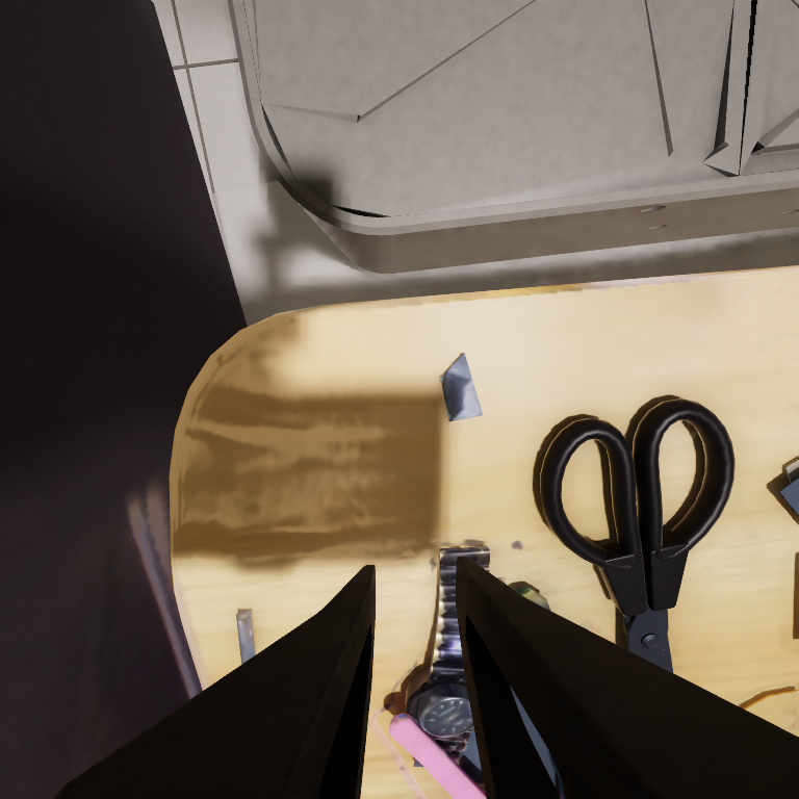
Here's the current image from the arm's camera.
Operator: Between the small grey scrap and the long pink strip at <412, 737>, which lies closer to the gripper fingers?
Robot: The small grey scrap.
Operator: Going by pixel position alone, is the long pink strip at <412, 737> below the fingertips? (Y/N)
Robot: Y.
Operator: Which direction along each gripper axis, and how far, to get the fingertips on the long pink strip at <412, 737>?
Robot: Right 0.1 cm, then down 9.4 cm, then forward 3.0 cm.
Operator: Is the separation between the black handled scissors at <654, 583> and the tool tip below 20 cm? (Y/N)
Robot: Y.
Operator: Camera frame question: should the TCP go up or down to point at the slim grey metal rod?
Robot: Down.
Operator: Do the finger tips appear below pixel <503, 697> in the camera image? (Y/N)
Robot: N.
